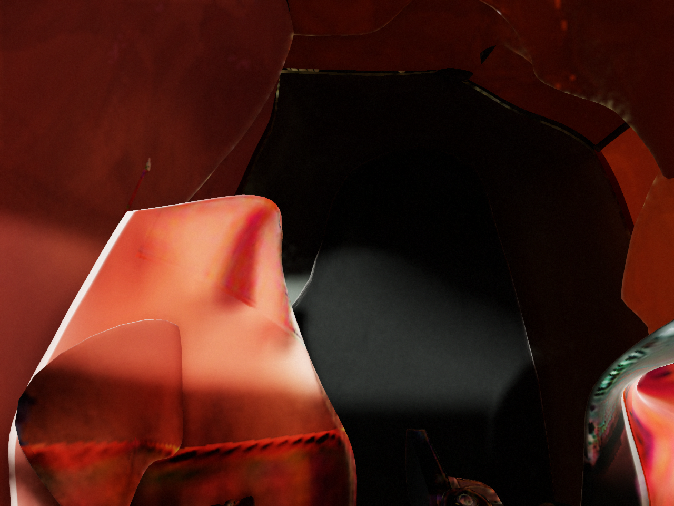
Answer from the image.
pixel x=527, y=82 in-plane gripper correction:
11.2 cm to the right, 17.6 cm up.
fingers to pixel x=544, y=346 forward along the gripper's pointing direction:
7.7 cm.
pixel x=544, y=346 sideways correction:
11.4 cm to the right.
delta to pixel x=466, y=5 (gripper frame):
6.4 cm to the right, 20.0 cm up, 5.7 cm forward.
